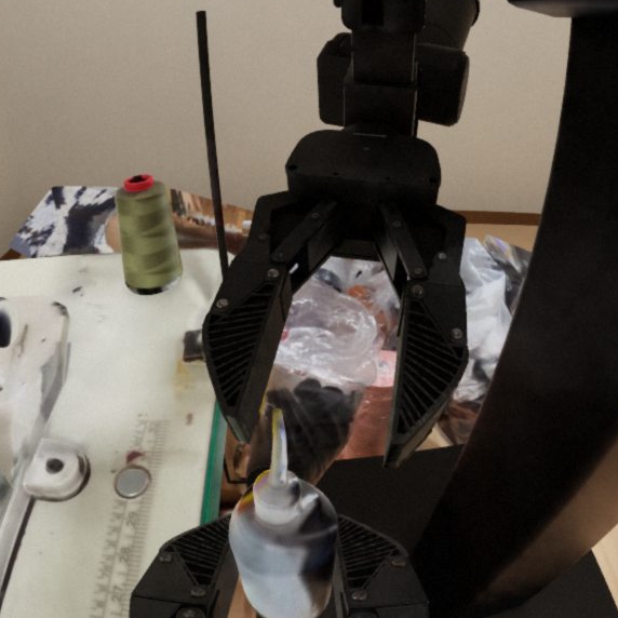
* **the olive green thread cone at <139, 203> offset above or below gripper aim (wrist camera):** 21.2 centimetres up
* **lateral correction for the olive green thread cone at <139, 203>:** Left
